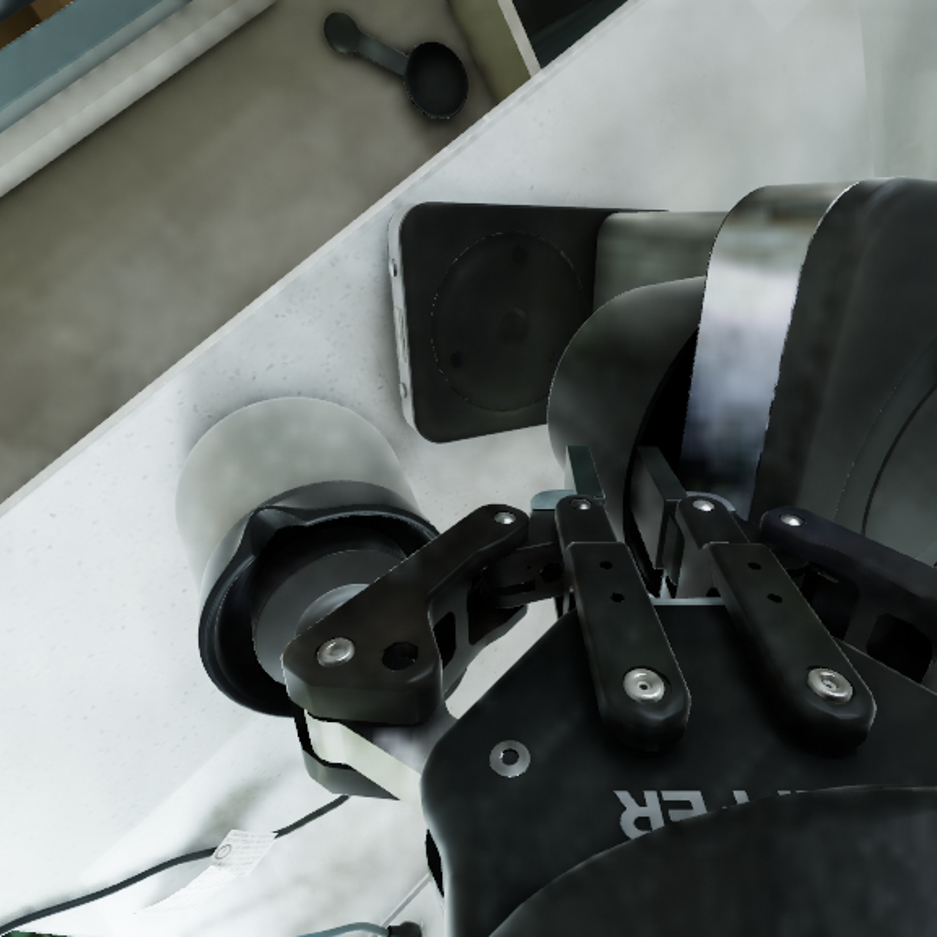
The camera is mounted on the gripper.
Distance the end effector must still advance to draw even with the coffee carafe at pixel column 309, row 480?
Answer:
10.5 centimeters.
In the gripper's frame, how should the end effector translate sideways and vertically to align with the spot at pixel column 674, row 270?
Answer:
Right 7.9 centimeters; up 4.4 centimeters.
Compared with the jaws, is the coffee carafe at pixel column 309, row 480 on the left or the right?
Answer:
Left.
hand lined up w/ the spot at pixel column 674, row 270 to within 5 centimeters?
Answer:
No.
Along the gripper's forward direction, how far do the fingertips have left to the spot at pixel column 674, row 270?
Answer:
23.0 centimeters.
